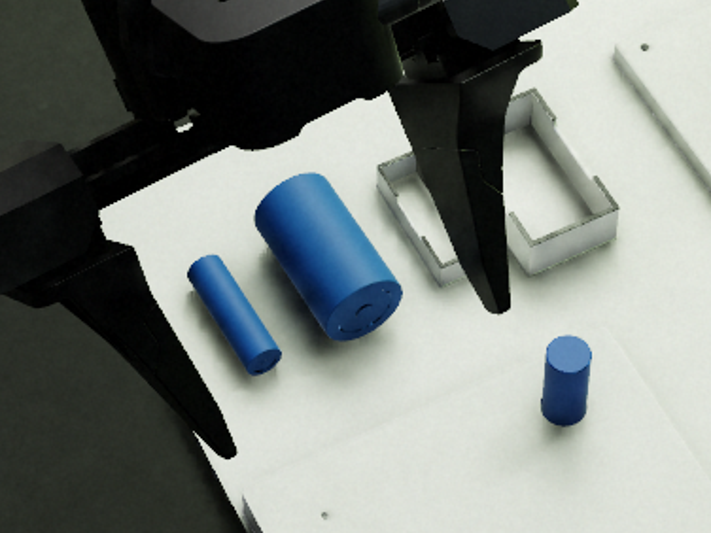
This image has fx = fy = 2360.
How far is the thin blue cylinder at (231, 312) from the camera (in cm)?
91.2
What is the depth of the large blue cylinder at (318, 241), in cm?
89.5
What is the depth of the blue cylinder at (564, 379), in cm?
82.1
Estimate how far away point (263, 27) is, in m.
0.56
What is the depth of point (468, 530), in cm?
82.4
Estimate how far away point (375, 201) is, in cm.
92.6
